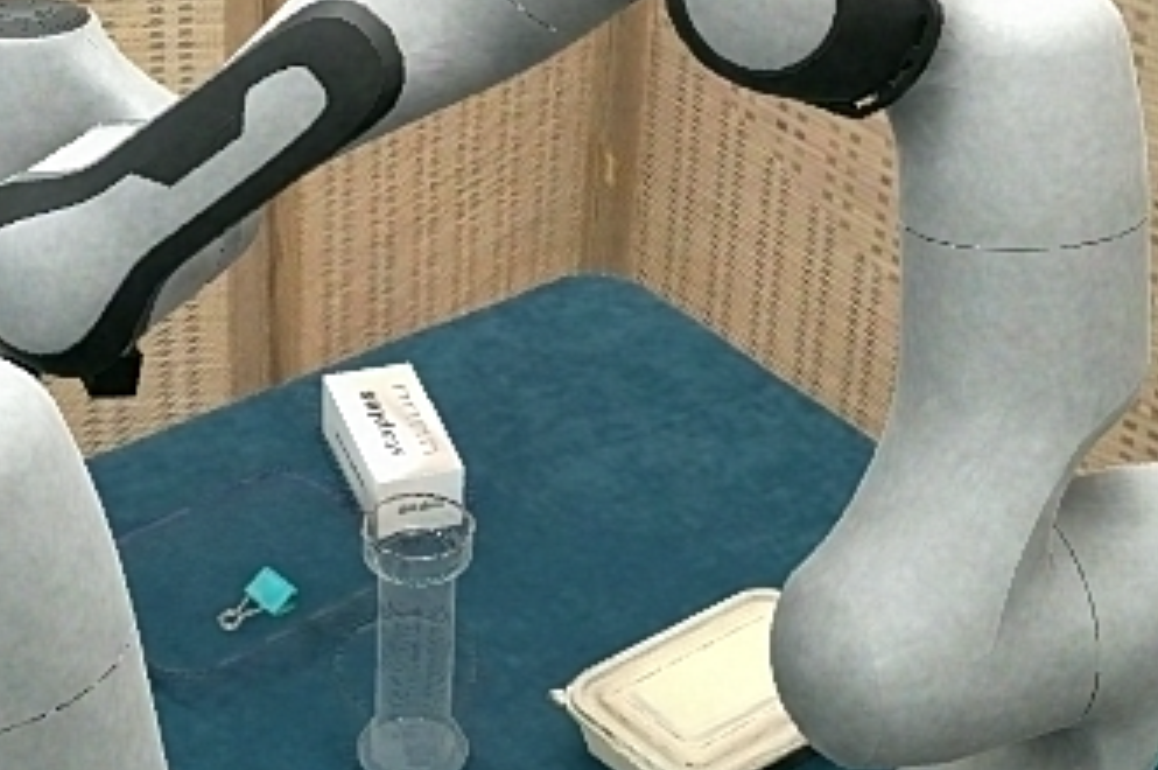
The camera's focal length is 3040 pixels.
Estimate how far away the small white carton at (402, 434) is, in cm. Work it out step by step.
True span ~ 7.3 cm
Edges: (341, 465), (437, 417)
Span in pixels = sqrt((437 - 341)**2 + (465 - 417)**2) = 107 px
Depth = focal length * true span / span in pixels = 3040 * 7.3 / 107 = 207.4 cm
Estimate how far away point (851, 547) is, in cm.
134.8
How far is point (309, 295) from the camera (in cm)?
248.8
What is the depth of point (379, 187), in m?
2.511
